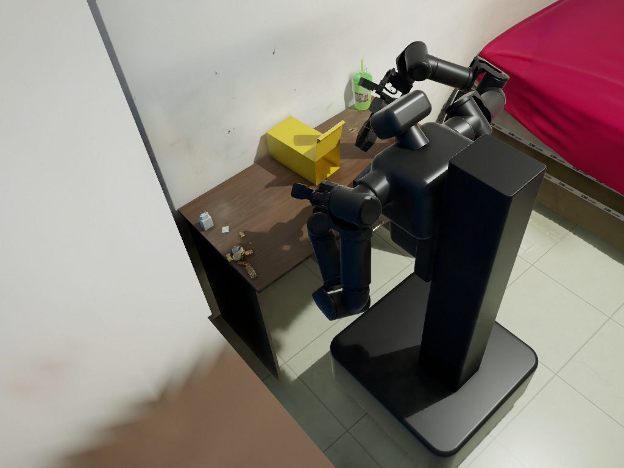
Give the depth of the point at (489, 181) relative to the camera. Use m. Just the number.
1.26
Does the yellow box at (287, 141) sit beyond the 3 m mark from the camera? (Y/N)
N.
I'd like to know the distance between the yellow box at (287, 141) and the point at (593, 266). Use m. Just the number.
1.67
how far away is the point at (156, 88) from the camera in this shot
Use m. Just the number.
1.74
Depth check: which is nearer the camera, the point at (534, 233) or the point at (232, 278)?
point at (232, 278)
